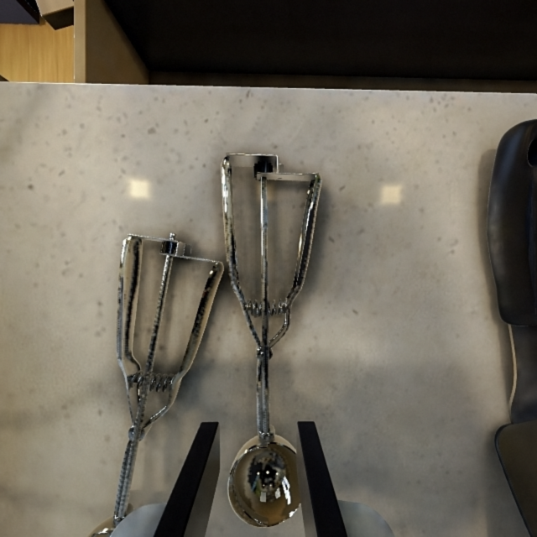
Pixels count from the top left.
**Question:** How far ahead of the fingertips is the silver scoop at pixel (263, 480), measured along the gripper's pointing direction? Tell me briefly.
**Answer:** 3.9 cm from the fingertips.

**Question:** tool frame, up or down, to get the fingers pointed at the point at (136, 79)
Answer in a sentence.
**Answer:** For pointing at the point at (136, 79), the required vertical shift in the gripper's frame is up.

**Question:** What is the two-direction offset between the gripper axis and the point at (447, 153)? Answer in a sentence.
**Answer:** The sideways and vertical offset from the gripper's axis to the point at (447, 153) is 12.4 cm to the right and 14.5 cm up.

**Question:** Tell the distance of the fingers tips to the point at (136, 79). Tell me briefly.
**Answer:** Approximately 42.7 cm.

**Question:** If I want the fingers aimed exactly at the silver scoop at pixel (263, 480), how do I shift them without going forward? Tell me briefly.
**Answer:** 0.1 cm to the right and 6.0 cm down.

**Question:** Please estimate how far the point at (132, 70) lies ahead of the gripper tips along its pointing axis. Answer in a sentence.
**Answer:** It's 20.9 cm.

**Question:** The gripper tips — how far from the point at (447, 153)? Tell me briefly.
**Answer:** 20.0 cm, roughly.

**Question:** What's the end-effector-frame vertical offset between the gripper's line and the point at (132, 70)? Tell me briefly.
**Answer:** 32.8 cm up in the wrist view.

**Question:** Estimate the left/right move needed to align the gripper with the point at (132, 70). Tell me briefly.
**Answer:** For the point at (132, 70): 17.8 cm to the left.

